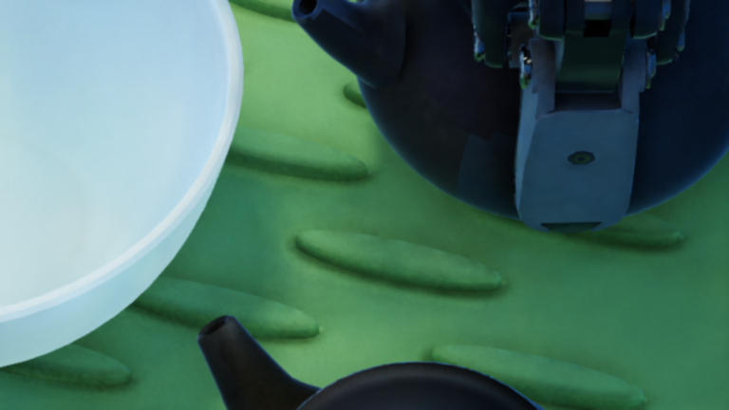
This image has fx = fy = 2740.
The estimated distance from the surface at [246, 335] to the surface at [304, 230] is eight centimetres.
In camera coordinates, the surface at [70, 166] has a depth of fifty-six centimetres.
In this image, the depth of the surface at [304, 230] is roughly fifty-six centimetres.
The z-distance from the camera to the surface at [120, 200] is fifty-five centimetres.
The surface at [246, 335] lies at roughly forty-nine centimetres from the camera.
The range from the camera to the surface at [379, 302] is fifty-five centimetres.
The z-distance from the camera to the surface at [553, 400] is fifty-four centimetres.
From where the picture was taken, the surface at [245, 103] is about fifty-eight centimetres away.
